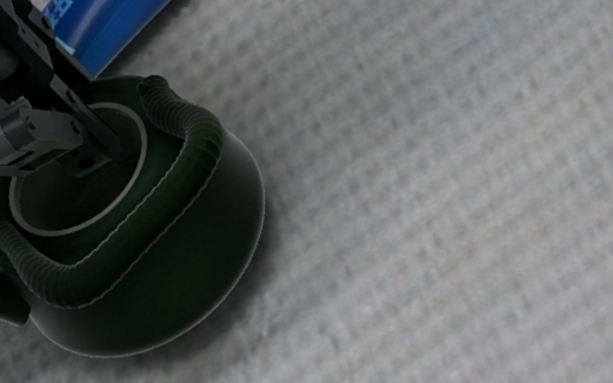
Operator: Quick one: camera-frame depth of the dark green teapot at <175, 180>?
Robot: 38.6 inches
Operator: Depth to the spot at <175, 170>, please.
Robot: 38.7 inches
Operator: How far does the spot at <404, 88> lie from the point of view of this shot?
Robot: 42.4 inches
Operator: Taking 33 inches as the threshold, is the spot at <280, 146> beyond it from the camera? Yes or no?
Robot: yes
